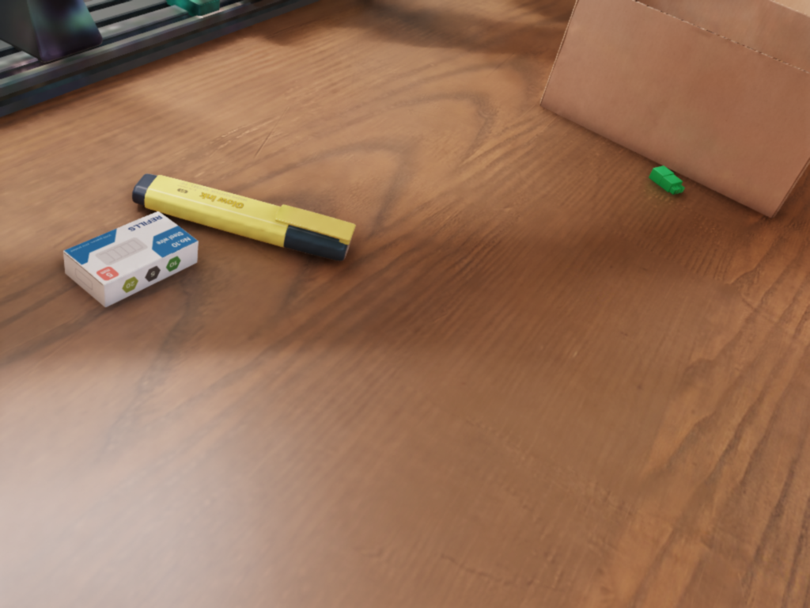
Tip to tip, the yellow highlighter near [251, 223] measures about 8 centimetres.
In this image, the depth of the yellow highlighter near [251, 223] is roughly 40 centimetres.
